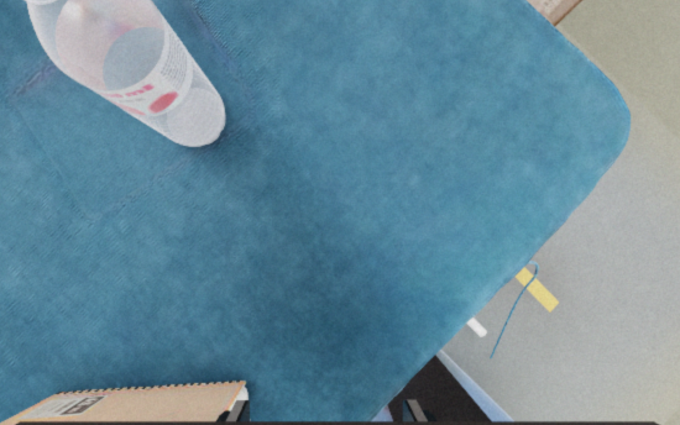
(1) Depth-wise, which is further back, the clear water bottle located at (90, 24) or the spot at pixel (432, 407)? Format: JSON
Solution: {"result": "spot at pixel (432, 407)"}
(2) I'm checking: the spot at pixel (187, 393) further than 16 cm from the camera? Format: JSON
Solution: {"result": true}
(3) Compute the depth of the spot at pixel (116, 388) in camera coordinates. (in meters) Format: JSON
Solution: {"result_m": 0.331}
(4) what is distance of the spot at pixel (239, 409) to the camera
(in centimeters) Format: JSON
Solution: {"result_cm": 16.3}
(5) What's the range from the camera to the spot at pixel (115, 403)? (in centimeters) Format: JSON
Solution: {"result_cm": 29.7}
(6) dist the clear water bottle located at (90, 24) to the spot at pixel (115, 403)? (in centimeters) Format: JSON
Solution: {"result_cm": 32.4}
